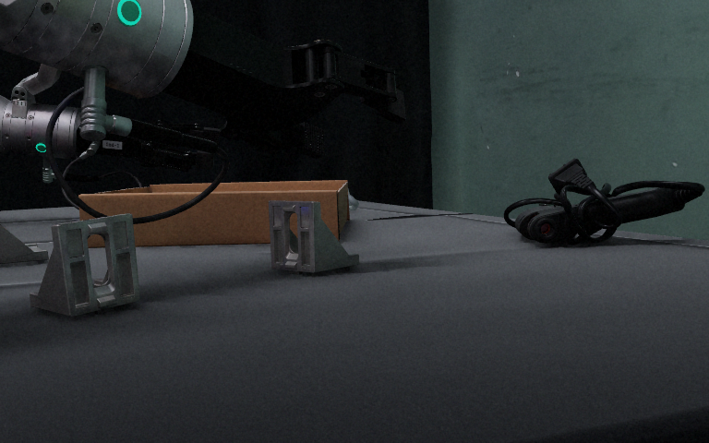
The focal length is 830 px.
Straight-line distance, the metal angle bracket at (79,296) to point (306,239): 0.142 m.
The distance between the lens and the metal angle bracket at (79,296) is 0.355 m.
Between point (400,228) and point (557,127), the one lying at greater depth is point (557,127).
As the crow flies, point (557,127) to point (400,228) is 0.550 m.
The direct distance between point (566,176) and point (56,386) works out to 0.435 m.
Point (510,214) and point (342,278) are 0.916 m apart.
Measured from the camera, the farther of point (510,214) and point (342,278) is point (510,214).
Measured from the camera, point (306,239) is 0.462 m away.
